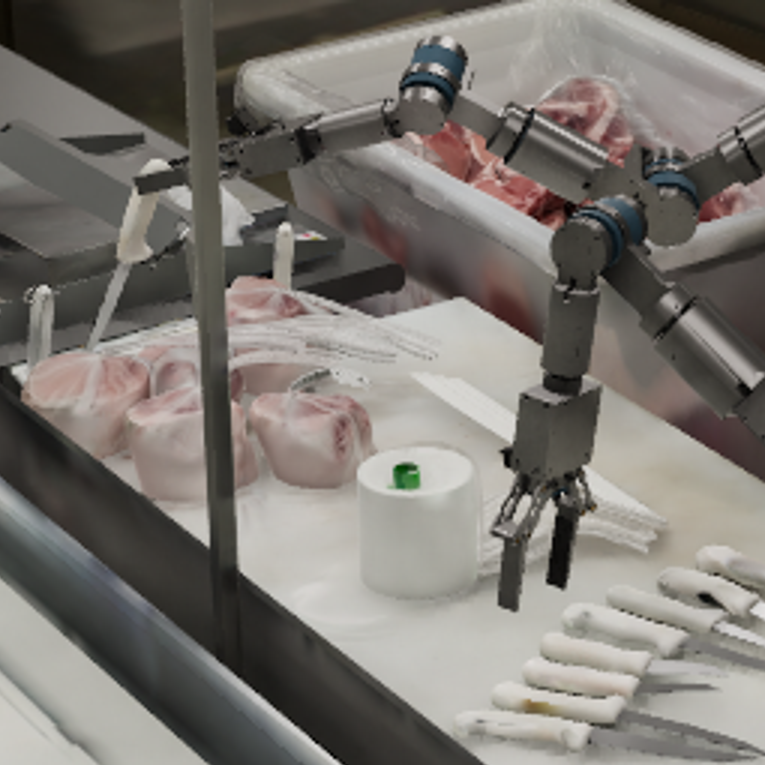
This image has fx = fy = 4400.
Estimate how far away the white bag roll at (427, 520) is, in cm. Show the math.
Physical size ≈ 13.1 cm
Edges: (357, 520), (483, 520)
Size in pixels = 483 - 357 = 126 px
Depth = focal length * physical size / size in pixels = 4400 * 13.1 / 126 = 457.5 cm
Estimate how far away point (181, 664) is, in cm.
429.4
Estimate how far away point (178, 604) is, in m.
4.620
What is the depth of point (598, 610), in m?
4.478
